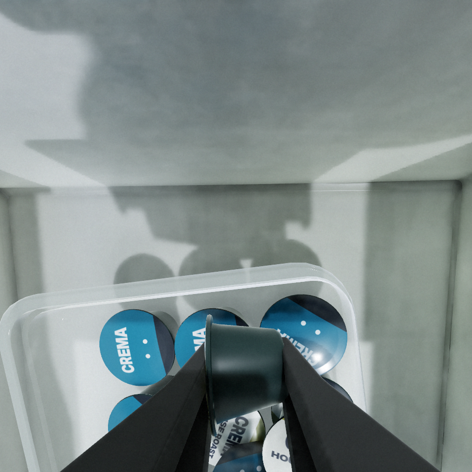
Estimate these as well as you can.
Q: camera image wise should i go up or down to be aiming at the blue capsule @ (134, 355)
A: down
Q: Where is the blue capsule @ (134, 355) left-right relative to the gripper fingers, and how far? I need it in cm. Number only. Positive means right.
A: -5.4
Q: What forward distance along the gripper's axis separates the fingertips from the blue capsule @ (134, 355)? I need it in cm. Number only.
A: 2.2
